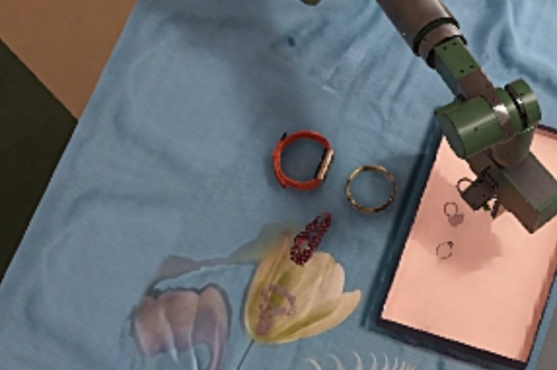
### For my lab report, what is the width of the orange smartwatch? Use a full sentence.
In reality, the orange smartwatch is 7 centimeters wide.

### Can you tell how far the orange smartwatch is from the camera? Use a full sentence.
The distance between the camera and the orange smartwatch comes out to 199 centimeters.

